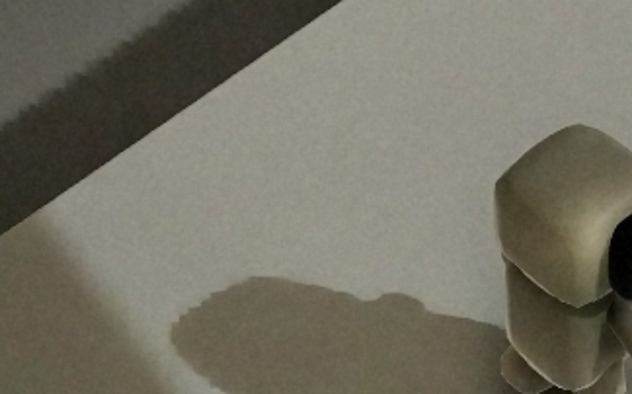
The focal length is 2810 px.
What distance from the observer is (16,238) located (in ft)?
2.038

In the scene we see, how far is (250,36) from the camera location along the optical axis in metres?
1.008

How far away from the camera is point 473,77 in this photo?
0.642 meters

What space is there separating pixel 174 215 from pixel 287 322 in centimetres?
4.0

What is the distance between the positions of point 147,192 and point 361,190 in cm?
4.8

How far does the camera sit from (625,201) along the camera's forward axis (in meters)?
0.527

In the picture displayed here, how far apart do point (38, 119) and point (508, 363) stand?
40.1cm

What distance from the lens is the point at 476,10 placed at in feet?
2.148

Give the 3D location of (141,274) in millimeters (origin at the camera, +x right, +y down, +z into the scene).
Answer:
(-38, 17, 612)

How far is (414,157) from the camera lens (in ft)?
2.059

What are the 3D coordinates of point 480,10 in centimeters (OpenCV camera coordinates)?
(3.8, -4.3, 65.5)

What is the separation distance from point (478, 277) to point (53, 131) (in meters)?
0.381

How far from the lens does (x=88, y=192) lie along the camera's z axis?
62.8 cm

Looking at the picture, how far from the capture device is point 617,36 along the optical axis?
2.120 ft
